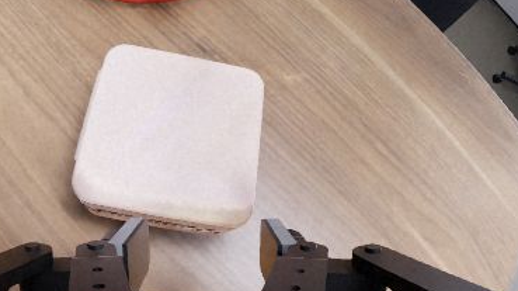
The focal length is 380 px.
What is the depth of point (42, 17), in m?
0.275
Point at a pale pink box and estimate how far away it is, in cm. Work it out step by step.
Pixel: (184, 176)
Edge pixels: (82, 124), (258, 157)
Apparent size = √((258 − 82)² + (157 − 124)²) = 179 px
Real size ≈ 9.9 cm
Distance = focal length × real size / apparent size = 380 × 9.9 / 179 = 21.0 cm
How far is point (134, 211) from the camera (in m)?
0.189
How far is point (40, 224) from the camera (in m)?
0.220
